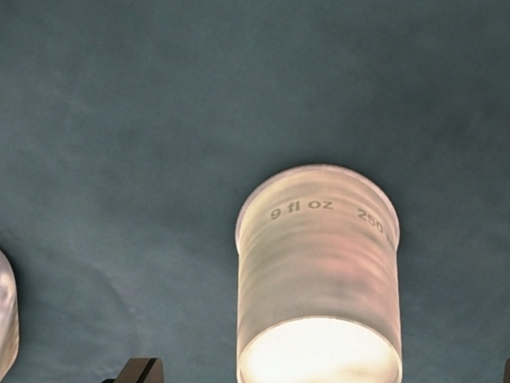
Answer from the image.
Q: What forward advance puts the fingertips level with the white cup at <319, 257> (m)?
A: About 0.042 metres.
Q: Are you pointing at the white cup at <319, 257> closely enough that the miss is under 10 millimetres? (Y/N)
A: N
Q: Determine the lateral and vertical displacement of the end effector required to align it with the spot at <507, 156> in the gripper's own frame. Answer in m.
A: Shift 0.077 metres to the right and 0.049 metres up.
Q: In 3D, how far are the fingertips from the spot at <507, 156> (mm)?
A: About 129 millimetres.
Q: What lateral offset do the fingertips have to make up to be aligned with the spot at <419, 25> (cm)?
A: 3.4 centimetres to the right, more or less.
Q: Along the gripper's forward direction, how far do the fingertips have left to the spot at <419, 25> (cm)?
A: 7.5 centimetres in the pointing direction.
